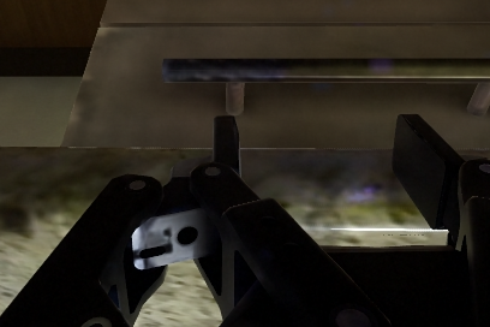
Is the separation between the spot at pixel (155, 174) and the tool tip below 3 centimetres? Yes or no? -> No
Is the separation between the spot at pixel (165, 16) and the tool tip below 30 centimetres? Yes or no? -> Yes
